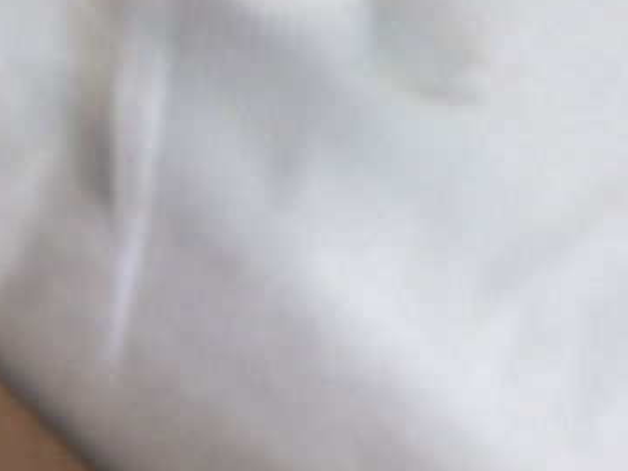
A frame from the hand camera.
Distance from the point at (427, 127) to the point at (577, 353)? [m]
Around 0.052 metres

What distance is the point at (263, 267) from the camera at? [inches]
Around 17.3 inches

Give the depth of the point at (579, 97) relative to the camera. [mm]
Around 381 millimetres

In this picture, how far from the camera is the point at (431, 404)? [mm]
Around 430 millimetres

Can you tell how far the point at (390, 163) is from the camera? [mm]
Around 410 millimetres

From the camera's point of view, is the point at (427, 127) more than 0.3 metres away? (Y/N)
Y

